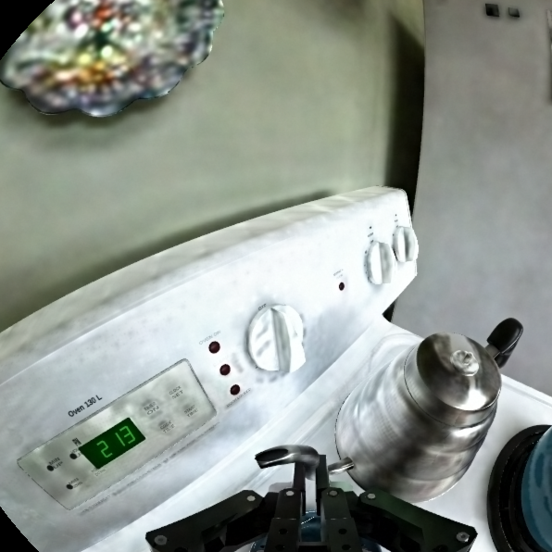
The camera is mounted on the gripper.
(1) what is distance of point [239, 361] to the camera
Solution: approximately 0.171 meters
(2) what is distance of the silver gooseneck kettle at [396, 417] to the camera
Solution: approximately 0.134 meters
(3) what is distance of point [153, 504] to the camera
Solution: approximately 0.122 meters
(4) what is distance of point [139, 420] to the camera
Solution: approximately 0.125 meters
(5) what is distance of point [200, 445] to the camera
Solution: approximately 0.150 meters
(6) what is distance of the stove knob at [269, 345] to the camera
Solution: approximately 0.177 meters
